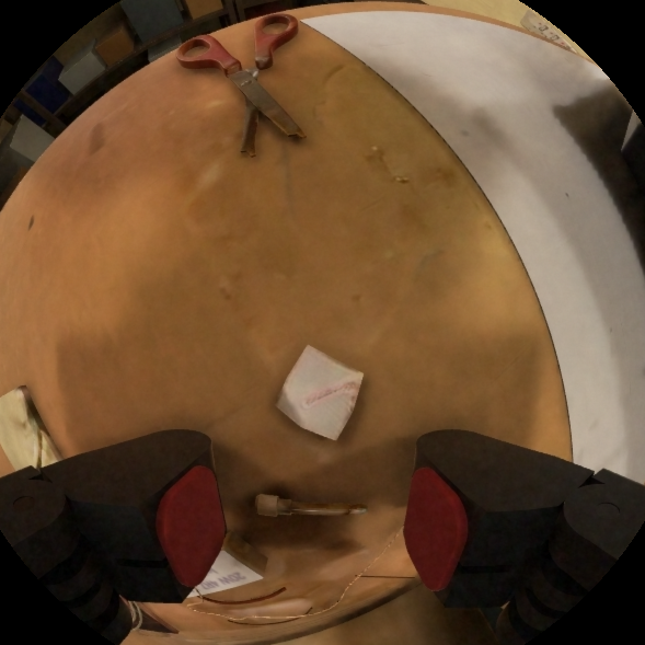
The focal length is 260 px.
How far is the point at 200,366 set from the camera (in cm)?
8.6

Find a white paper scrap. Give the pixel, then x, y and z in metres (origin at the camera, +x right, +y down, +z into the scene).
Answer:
(307,388), at (-0.005, 0.022, 0.084)

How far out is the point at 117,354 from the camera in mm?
85

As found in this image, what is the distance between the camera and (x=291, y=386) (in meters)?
0.084

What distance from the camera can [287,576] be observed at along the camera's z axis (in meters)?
0.083

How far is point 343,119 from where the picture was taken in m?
0.090

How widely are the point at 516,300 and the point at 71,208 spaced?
0.226 m

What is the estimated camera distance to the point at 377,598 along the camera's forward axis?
83 mm

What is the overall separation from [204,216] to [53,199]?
128 mm

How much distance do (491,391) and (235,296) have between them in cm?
10.4

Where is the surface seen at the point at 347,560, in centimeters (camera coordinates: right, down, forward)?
(1.2, 10.8, 8.4)

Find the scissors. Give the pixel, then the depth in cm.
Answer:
(245, 85), 8.7 cm

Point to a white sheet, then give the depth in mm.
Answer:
(527,146), 90 mm

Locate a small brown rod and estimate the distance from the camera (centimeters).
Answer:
[285,507], 7.7 centimeters

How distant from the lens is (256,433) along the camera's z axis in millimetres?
86

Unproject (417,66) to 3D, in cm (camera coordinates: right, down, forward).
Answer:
(5.5, -14.6, 9.1)

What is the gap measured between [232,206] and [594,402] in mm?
209

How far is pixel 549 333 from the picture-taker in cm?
8.8
